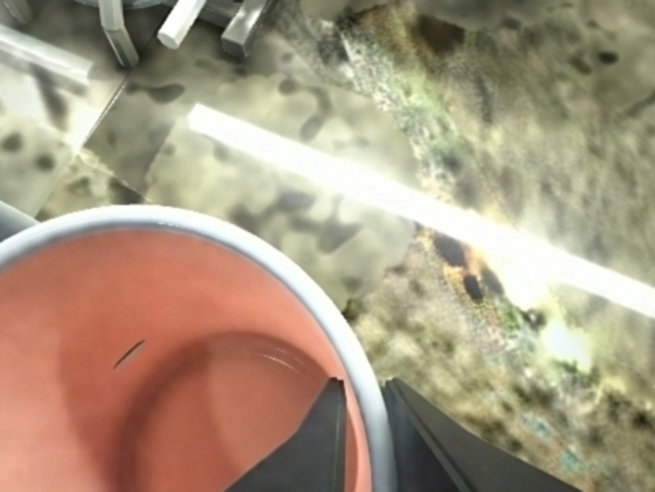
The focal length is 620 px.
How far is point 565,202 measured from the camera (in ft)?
0.755

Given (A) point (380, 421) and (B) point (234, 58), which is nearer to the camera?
(A) point (380, 421)

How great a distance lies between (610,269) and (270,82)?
0.146 m

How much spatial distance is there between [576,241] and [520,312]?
0.035 m

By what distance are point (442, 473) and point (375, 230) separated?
0.162 meters

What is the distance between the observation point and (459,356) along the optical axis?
21.1cm

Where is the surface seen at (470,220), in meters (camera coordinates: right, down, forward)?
(0.053, -0.009, 0.227)

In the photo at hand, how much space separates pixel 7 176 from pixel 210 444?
0.419ft

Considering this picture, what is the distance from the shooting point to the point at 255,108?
9.50 inches

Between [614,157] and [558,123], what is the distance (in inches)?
0.97

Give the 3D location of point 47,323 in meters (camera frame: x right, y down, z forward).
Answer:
(-0.065, 0.018, 0.142)

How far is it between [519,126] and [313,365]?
0.411 feet

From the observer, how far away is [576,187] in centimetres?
23.2

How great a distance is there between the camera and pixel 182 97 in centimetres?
24.3

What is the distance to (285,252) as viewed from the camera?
8.76 inches

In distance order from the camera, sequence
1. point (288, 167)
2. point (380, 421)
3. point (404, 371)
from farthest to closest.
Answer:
point (288, 167) > point (404, 371) > point (380, 421)

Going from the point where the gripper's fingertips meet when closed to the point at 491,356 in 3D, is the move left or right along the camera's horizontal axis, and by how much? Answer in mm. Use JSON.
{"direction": "right", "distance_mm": 50}

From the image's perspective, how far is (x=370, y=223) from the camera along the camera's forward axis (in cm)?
22.7

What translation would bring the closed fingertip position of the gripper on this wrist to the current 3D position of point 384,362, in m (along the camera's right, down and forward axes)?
(0.013, 0.011, 0.092)

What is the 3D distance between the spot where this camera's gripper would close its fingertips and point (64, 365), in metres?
0.083

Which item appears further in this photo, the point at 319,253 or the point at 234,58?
the point at 234,58

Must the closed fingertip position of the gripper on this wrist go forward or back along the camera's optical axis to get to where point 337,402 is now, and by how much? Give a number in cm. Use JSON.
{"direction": "back", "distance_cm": 2.4}

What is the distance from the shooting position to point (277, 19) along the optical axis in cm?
25.5

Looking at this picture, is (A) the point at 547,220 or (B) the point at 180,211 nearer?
(B) the point at 180,211

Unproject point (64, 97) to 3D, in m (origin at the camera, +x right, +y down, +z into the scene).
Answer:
(-0.103, -0.058, 0.242)

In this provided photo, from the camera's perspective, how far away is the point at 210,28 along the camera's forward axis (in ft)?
0.831

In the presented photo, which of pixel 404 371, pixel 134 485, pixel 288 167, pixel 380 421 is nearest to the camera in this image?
pixel 380 421
